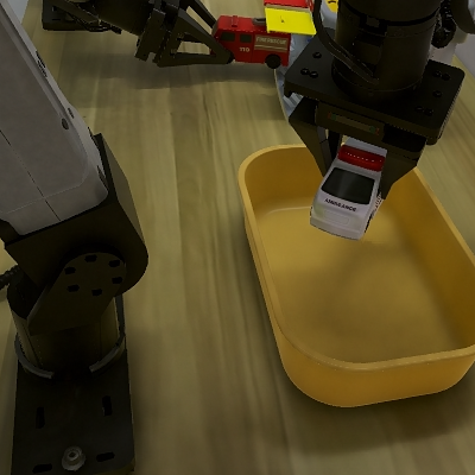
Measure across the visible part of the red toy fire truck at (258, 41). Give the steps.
Physical span ~ 8.8 cm
Endpoints: (213, 37), (289, 45)
Apparent span = sqrt((289 - 213)**2 + (45 - 37)**2) = 76 px
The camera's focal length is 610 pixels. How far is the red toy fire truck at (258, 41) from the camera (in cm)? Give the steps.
Depth = focal length * physical span / apparent span = 610 * 8.8 / 76 = 70.6 cm
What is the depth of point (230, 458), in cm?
39.1
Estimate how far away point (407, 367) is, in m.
0.395
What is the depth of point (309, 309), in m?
0.488
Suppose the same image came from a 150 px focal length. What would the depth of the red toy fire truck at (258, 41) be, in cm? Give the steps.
Depth = focal length * physical span / apparent span = 150 * 8.8 / 76 = 17.4 cm
